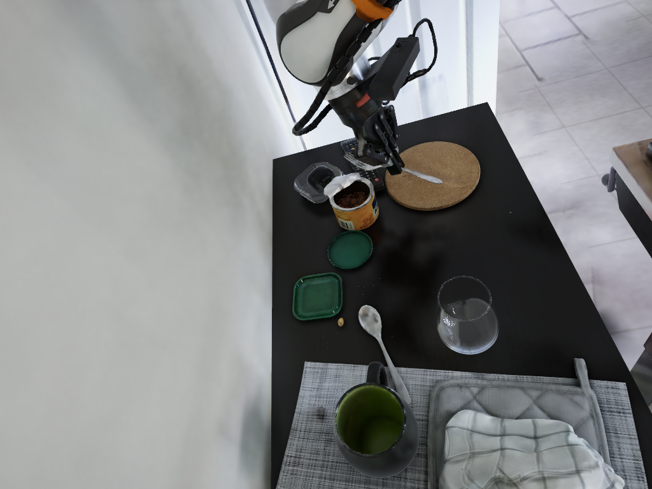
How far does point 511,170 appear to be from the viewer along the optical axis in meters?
0.837

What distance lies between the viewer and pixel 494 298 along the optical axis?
69.1 cm

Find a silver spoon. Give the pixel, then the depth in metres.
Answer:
(368, 323), 0.719 metres

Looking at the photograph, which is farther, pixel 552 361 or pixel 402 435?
pixel 552 361

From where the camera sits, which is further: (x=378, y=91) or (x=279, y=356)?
(x=279, y=356)

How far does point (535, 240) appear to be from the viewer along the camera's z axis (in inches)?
28.85

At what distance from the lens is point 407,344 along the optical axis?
2.245 ft

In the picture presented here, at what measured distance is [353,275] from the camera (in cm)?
78.8

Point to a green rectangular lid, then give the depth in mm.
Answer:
[318,298], 775 mm

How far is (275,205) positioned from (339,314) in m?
0.315

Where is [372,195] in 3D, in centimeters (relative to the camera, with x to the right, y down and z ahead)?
(8.4, -8.9, 80.5)

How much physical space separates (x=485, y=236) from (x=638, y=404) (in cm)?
32.2

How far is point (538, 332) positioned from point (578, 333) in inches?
2.00

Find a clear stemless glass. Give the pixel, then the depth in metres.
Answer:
(473, 331), 0.579 metres

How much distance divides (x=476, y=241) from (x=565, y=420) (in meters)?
0.309

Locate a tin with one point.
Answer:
(335,190)

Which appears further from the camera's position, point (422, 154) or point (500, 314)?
point (422, 154)

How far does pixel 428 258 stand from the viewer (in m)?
0.767

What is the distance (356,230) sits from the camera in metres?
0.840

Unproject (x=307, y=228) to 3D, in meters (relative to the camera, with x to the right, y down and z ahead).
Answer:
(-0.038, -0.033, 0.886)

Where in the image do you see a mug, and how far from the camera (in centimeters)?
[375,417], 62.2 centimeters

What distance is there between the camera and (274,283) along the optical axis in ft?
2.708
